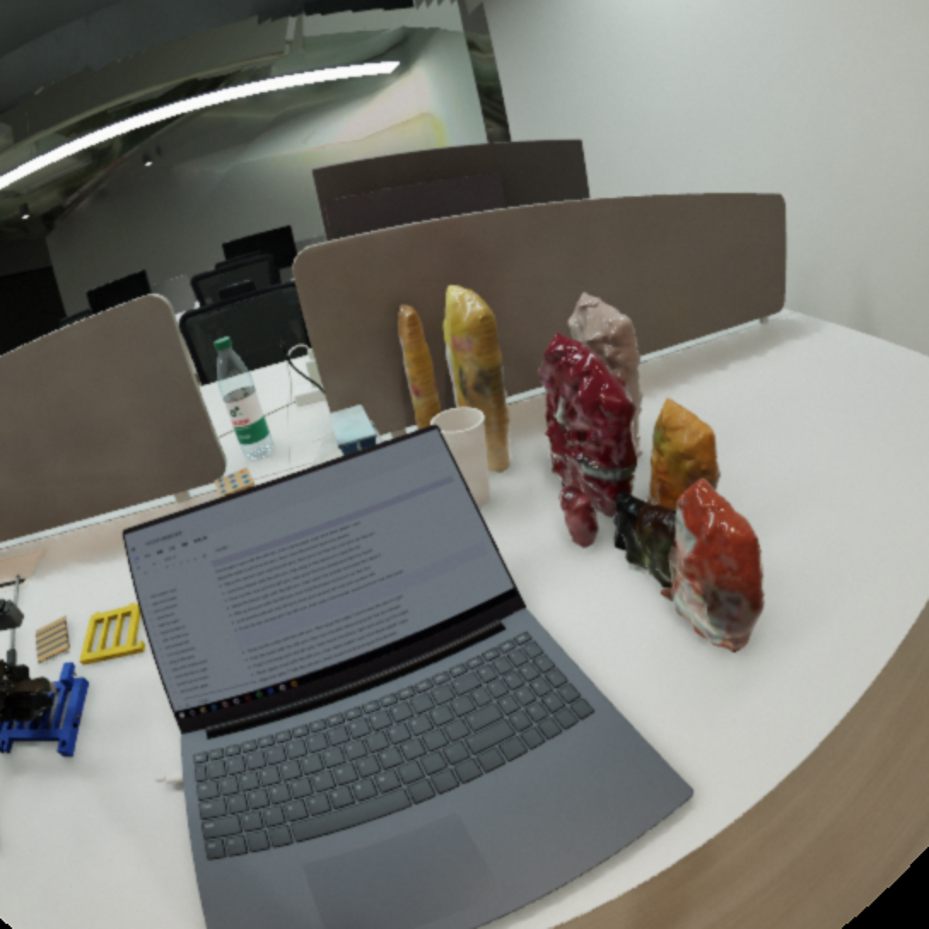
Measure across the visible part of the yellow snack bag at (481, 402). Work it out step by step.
Actual size ≈ 25.5 cm
Edges: (462, 286), (493, 471)
Size in pixels = √((493 - 462)² + (471 - 286)²) = 188 px
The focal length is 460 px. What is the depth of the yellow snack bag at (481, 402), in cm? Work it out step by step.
Distance from the camera = focal length · actual size / size in pixels = 460 · 25.5 / 188 = 62.4 cm
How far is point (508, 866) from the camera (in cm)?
18.5
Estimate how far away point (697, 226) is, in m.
0.811
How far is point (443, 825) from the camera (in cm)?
22.1
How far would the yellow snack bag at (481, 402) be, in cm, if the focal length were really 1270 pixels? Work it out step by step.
Distance from the camera = focal length · actual size / size in pixels = 1270 · 25.5 / 188 = 172.3 cm
